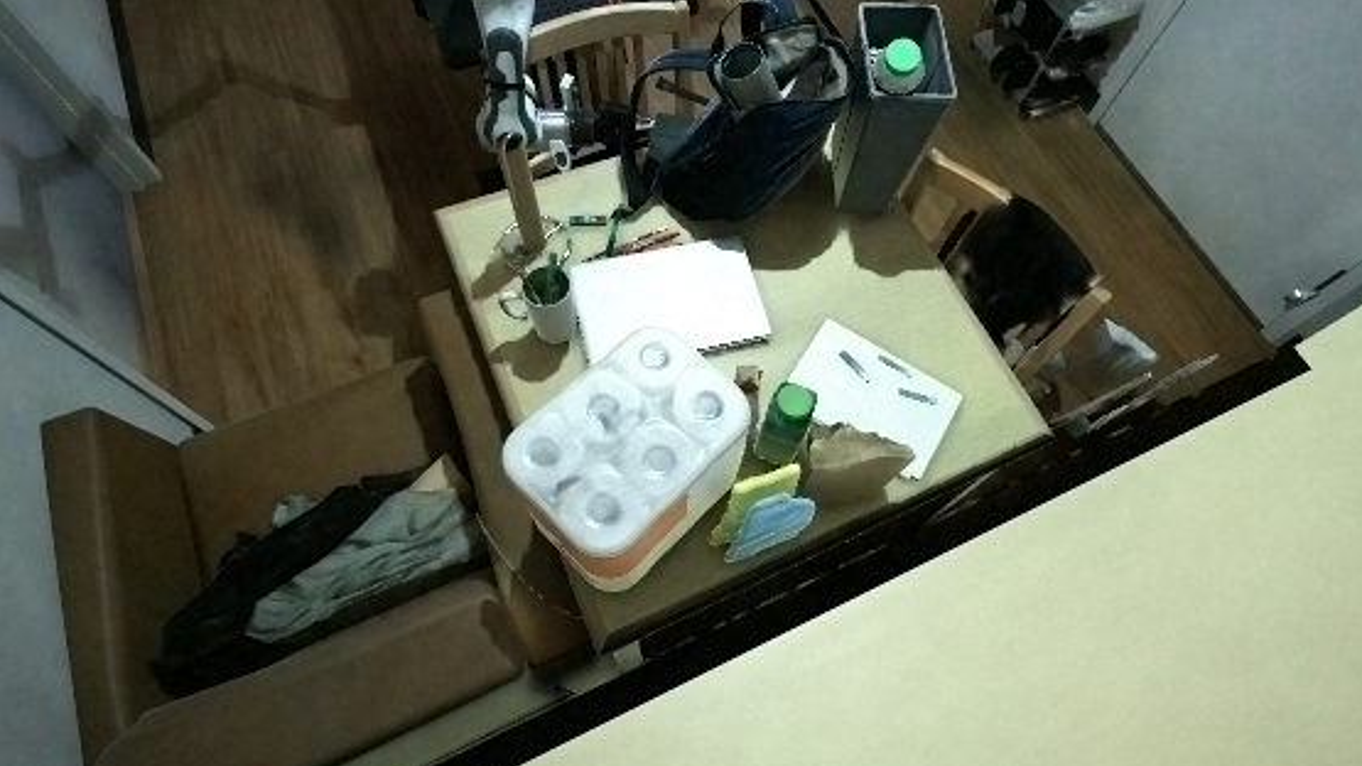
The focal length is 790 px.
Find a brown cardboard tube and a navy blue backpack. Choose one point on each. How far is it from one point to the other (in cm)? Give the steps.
Brown cardboard tube: at (533, 239), depth: about 148.9 cm
Navy blue backpack: at (747, 170), depth: about 143.5 cm
Difference across the image: about 42.1 cm
Depth difference = 148.9 - 143.5 = 5.4 cm
Total distance = sqrt(difference across the image^2 + depth difference^2) = sqrt(42.1^2 + 5.4^2) = 42.4 cm
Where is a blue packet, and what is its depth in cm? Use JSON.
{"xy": [781, 511], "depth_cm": 116.3}
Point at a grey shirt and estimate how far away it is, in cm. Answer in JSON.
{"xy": [425, 526], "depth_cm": 149.9}
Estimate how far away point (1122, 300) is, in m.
2.56
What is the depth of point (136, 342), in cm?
208.7
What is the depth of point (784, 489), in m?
1.20
